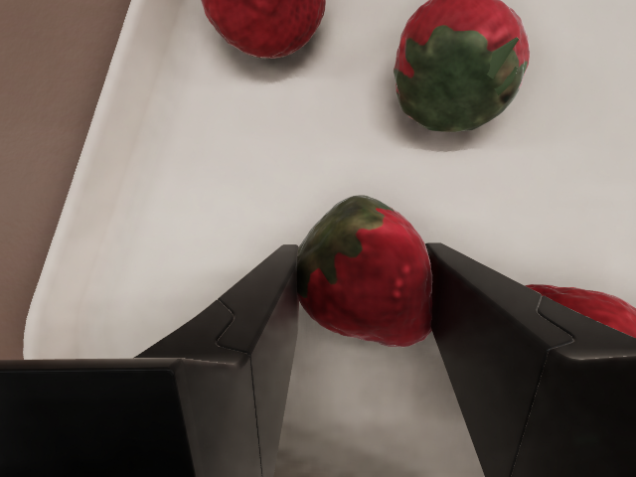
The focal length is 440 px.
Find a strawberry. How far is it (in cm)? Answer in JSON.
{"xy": [364, 285], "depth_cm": 8.9}
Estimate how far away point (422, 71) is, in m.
0.099
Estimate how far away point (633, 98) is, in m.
0.121
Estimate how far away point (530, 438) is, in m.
0.066
